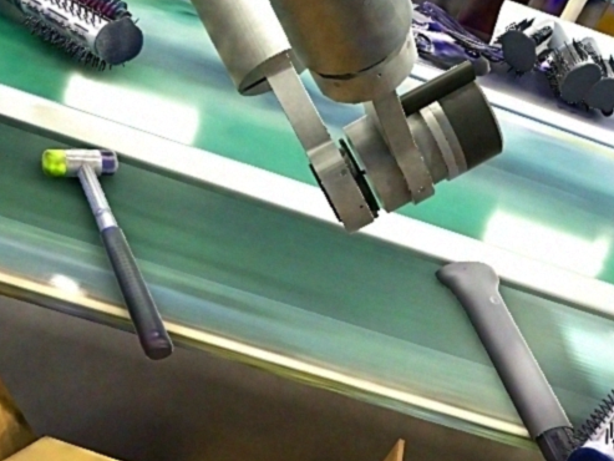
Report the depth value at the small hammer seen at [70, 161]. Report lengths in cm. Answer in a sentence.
The distance between the camera and the small hammer seen at [70, 161] comes out to 71.2 cm.
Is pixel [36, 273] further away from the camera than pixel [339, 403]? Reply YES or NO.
NO
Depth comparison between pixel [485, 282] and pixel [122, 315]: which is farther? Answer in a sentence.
Out of pixel [485, 282] and pixel [122, 315], the one further from the camera is pixel [485, 282].
